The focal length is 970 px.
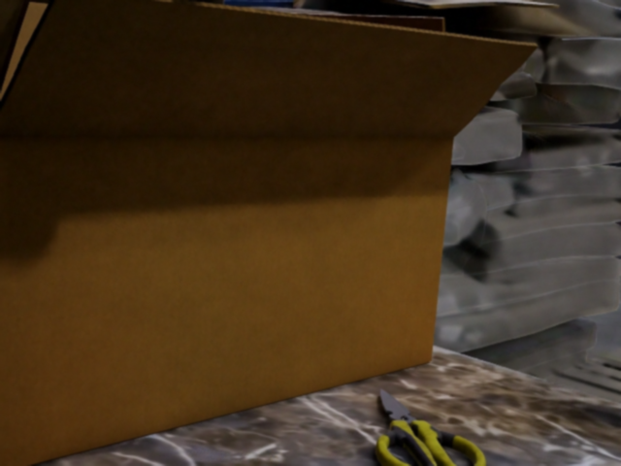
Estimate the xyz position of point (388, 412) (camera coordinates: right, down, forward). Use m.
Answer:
(0.074, 0.171, 0.926)

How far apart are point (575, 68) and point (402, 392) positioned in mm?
1936

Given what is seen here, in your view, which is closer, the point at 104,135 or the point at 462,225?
the point at 104,135

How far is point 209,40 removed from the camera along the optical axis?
72.0 cm

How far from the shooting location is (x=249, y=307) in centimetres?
90.0

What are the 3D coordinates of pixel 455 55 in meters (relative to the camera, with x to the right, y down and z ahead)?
(0.137, -0.168, 0.921)

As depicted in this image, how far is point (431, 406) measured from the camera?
97.4 centimetres

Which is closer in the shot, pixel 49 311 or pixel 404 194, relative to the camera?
pixel 49 311

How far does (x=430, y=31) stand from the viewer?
867mm

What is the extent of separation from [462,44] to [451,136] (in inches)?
6.85

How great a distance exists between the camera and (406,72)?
2.957 feet

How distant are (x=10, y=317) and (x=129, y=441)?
16.8 centimetres

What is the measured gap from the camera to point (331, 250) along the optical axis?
0.964m

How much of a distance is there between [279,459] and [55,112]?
0.338 metres

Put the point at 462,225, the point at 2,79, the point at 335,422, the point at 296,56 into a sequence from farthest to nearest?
the point at 462,225, the point at 335,422, the point at 296,56, the point at 2,79

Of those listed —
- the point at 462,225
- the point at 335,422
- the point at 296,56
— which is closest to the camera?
the point at 296,56

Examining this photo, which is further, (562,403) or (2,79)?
(562,403)

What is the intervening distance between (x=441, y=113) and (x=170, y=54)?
37.8 centimetres

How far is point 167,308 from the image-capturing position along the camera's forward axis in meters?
0.832

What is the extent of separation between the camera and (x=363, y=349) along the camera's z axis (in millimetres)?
1026

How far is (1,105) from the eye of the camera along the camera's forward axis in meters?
0.672

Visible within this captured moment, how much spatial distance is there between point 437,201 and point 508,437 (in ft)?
0.928

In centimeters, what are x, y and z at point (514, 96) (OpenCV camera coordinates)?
(53.5, -35.7, 254.6)
